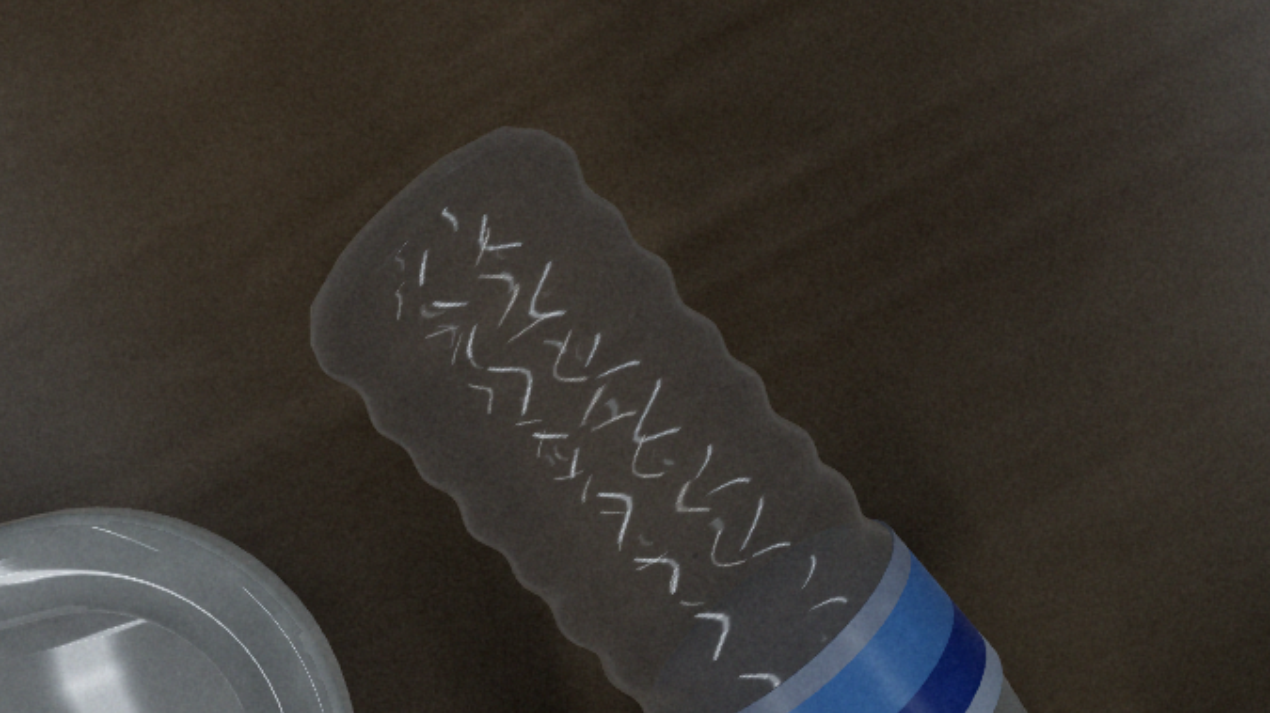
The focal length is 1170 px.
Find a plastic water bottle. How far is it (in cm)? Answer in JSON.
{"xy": [576, 365], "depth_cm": 19.7}
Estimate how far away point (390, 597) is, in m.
0.264
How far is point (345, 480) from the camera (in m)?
0.260
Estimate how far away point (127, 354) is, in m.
0.254
